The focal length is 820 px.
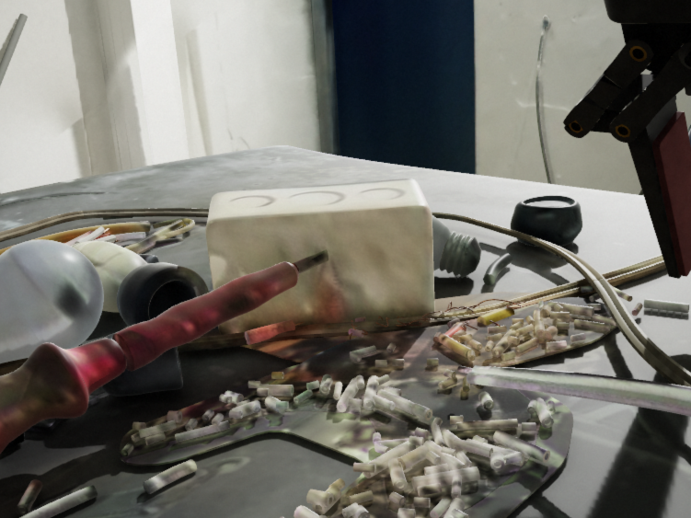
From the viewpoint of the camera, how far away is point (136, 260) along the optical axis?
16.17 inches

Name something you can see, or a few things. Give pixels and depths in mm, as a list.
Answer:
- red screwdriver [17,398]: 264 mm

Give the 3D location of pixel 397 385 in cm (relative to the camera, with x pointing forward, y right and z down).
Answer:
(31.6, 2.0, 4.9)

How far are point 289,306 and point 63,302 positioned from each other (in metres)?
0.098

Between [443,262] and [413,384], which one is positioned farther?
[443,262]

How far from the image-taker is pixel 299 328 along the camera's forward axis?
36.7 centimetres

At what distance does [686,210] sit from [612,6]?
104 mm

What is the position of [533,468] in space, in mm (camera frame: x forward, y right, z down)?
(257, 59, 66)

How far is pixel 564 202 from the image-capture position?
471 mm

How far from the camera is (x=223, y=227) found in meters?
0.355

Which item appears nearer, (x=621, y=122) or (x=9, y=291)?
(x=621, y=122)

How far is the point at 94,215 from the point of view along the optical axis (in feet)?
1.822

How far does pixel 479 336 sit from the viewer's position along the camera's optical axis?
353mm

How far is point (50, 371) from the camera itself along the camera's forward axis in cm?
27.0

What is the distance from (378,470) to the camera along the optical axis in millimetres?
258

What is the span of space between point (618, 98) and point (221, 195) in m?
0.186

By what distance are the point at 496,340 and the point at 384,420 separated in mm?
75

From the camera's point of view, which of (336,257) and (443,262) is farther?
(443,262)
